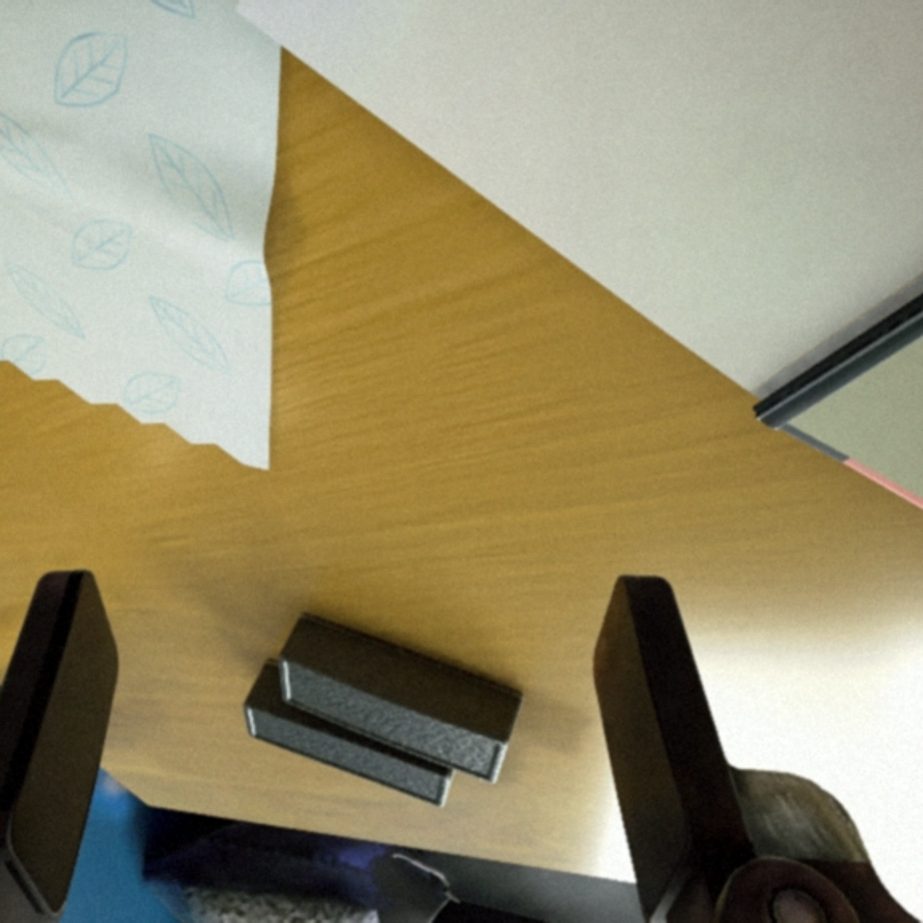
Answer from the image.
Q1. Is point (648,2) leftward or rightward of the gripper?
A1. right

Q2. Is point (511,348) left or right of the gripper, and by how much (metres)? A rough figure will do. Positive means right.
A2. 0.05

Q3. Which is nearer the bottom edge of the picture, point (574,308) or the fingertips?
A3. The fingertips

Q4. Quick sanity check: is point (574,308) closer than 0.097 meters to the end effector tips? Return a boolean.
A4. False

